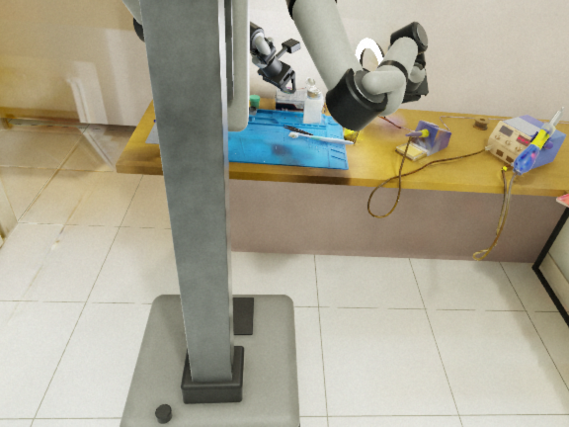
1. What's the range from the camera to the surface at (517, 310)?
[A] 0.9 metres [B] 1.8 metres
B
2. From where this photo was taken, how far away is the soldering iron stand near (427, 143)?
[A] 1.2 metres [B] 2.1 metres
A
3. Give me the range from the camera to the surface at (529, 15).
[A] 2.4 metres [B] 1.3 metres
B
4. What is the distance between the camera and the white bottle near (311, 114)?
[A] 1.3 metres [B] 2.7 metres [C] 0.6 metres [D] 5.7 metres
A
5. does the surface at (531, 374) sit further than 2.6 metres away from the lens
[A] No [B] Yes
A
